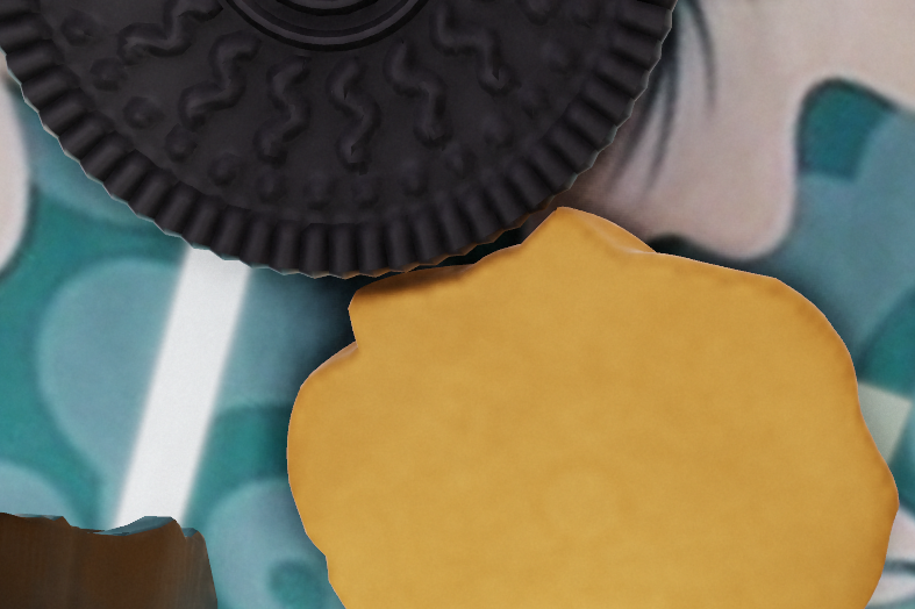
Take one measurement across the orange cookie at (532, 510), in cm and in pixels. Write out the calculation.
Physical size ≈ 4.1 cm
Edges: (334, 591), (856, 381)
Size in pixels = √((856 - 334)² + (591 - 381)²) = 563 px
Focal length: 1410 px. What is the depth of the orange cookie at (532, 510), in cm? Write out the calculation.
Distance = focal length × physical size / size in pixels = 1410 × 4.1 / 563 = 10.3 cm
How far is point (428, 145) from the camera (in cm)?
9.3
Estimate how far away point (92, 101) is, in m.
0.093
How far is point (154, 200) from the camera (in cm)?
9.3
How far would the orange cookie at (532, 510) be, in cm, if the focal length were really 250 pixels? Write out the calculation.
Distance = focal length × physical size / size in pixels = 250 × 4.1 / 563 = 1.8 cm
